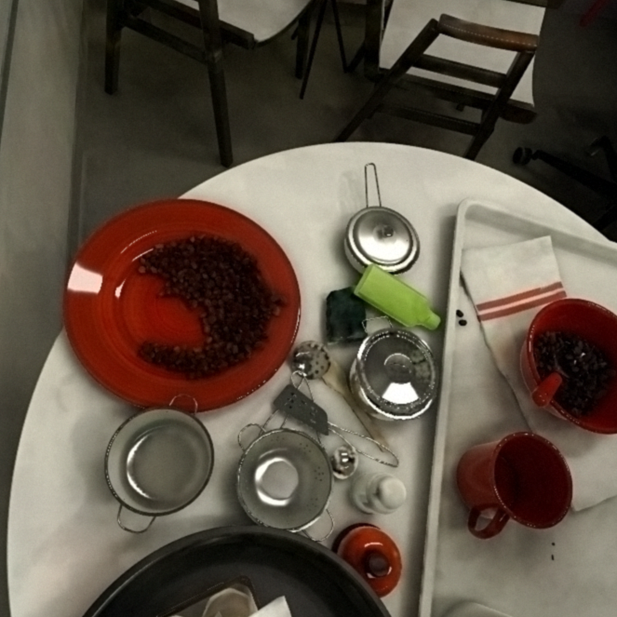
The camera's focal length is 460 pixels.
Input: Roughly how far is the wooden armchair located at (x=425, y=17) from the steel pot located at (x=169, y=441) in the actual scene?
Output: 1449 millimeters
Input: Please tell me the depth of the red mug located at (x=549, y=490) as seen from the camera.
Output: 491 millimeters
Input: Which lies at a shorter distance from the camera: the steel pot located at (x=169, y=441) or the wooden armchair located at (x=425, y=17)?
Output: the steel pot
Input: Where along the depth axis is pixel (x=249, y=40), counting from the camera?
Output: 1104 millimeters
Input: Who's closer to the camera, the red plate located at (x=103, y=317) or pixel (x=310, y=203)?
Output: the red plate located at (x=103, y=317)
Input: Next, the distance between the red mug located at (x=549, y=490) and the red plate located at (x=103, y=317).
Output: 511 millimeters
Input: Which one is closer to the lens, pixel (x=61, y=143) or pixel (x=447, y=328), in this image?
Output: pixel (x=447, y=328)
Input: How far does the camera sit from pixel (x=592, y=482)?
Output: 558 millimeters
